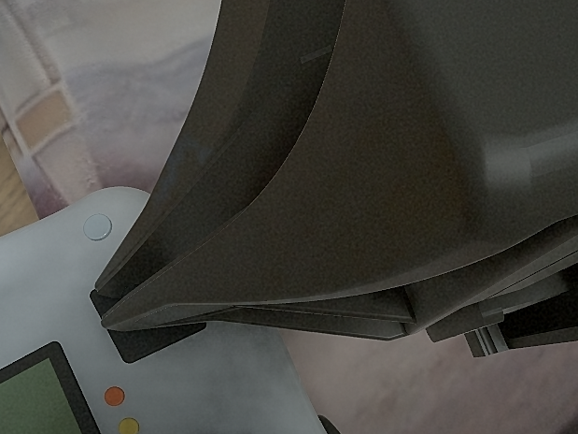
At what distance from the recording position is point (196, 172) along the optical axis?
0.266 ft

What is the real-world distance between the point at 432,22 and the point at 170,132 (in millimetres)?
207

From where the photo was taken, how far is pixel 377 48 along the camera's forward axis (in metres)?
0.03

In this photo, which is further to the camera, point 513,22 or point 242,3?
point 242,3

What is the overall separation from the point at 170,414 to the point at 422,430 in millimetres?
120

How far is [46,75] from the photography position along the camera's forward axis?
0.22m

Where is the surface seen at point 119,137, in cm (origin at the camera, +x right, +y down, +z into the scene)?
(-8.2, -3.8, 21.5)

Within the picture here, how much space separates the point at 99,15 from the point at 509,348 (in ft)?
0.80

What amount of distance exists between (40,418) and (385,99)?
12.7 centimetres

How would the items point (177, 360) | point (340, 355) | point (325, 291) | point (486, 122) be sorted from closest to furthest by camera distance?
point (486, 122) → point (325, 291) → point (177, 360) → point (340, 355)

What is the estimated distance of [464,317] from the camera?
0.08m

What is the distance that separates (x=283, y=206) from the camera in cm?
5.9

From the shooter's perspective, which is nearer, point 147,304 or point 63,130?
point 147,304

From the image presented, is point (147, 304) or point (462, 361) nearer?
point (147, 304)

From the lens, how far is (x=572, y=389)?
215 millimetres

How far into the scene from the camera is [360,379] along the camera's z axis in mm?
196

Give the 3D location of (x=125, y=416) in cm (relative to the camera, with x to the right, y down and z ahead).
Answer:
(-4.4, 5.4, 11.9)

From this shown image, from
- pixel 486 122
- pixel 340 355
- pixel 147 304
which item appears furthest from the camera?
pixel 340 355

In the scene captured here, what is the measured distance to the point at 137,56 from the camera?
0.23 metres

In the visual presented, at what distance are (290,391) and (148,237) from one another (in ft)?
0.21

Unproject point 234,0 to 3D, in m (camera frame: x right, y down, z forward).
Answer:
(-0.008, -0.030, 0.065)

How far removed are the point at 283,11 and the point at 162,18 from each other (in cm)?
21.5

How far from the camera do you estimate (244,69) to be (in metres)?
0.07
